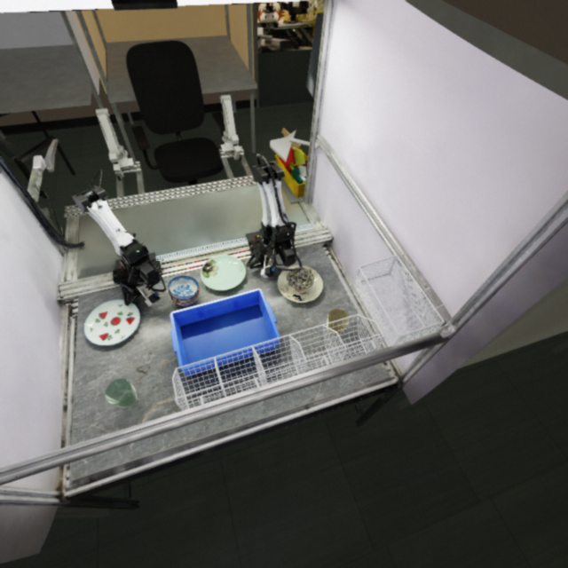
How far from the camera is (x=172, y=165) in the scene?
235.6 centimetres

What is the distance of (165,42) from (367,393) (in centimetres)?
243.1

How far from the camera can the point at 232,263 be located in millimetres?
1469

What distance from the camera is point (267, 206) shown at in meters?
1.341

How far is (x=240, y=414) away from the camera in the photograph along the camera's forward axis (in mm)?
1097

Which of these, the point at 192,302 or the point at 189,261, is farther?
the point at 189,261

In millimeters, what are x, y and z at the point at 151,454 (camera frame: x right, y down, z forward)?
(-424, 546, 1024)

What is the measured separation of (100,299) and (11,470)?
31.00 inches

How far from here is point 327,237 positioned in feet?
5.289

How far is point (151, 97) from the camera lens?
2.246 meters

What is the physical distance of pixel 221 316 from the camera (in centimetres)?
131.1

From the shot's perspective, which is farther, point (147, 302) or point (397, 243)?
point (147, 302)

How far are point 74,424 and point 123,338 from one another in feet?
1.037

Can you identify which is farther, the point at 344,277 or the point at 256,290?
the point at 344,277

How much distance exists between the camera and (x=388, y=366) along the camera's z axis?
1235mm

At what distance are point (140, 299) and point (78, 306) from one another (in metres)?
0.244

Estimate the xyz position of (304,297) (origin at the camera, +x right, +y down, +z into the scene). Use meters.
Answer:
(0.090, 0.059, 1.374)
